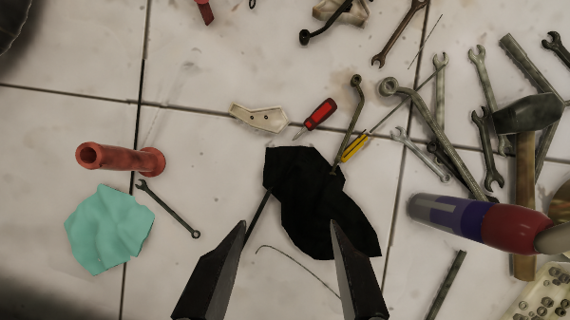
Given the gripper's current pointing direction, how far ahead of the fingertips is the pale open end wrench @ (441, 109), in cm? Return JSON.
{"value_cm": 20.1}
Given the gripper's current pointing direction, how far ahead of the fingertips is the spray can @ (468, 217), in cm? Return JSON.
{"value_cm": 6.4}
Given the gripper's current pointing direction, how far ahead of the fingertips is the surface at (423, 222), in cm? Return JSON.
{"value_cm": 10.4}
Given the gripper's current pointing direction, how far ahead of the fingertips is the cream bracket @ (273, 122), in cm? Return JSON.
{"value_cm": 18.5}
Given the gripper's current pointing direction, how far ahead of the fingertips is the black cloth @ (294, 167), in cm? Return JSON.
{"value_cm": 14.7}
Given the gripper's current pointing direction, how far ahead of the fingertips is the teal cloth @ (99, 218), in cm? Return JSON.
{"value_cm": 11.3}
